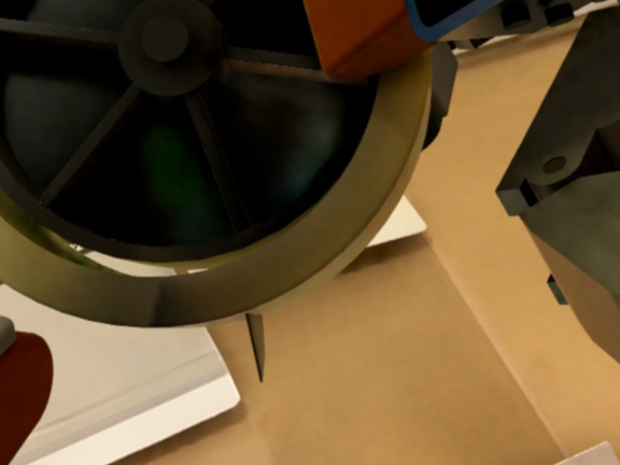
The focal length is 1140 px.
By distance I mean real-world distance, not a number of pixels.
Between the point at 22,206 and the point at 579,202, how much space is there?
3.79 inches

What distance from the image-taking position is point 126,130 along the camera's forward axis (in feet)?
0.660

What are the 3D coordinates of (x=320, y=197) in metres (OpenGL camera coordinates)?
(0.002, 0.006, -0.188)

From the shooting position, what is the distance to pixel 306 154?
200mm

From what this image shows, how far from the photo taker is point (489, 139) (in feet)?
1.839

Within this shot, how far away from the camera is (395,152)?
0.611ft

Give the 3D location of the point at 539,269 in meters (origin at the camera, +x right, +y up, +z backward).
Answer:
(0.106, -0.017, -0.519)

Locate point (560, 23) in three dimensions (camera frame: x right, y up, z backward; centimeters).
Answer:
(3.4, 2.8, -15.2)

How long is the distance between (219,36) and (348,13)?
1.27 inches

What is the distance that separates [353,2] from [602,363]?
361 millimetres

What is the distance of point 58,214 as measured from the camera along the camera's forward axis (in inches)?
7.71

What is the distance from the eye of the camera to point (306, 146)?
20.0cm

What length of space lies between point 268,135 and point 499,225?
0.344 m

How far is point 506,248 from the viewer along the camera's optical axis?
523 millimetres

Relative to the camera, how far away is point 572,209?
20.0 cm

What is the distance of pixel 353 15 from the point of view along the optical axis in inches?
6.59

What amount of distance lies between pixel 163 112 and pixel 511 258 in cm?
34.0
